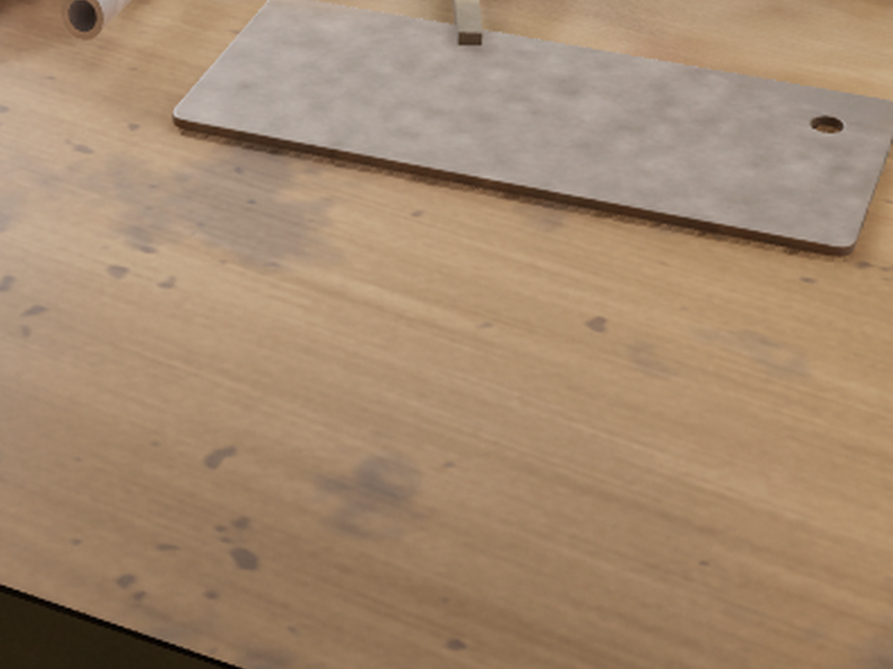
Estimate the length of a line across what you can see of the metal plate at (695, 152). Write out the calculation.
Actual span ≈ 23.4 cm
Edge pixels: (221, 54), (879, 181)
Span in the image = √((879 - 221)² + (181 - 54)²) = 670 px
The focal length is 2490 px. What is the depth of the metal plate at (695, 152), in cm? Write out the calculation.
Depth = focal length · actual span / span in the image = 2490 · 23.4 / 670 = 87.0 cm
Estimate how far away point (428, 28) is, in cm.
91.4
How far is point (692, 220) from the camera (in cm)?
79.8
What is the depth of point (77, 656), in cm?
65.5
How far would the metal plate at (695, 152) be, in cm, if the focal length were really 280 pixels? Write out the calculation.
Depth = focal length · actual span / span in the image = 280 · 23.4 / 670 = 9.8 cm
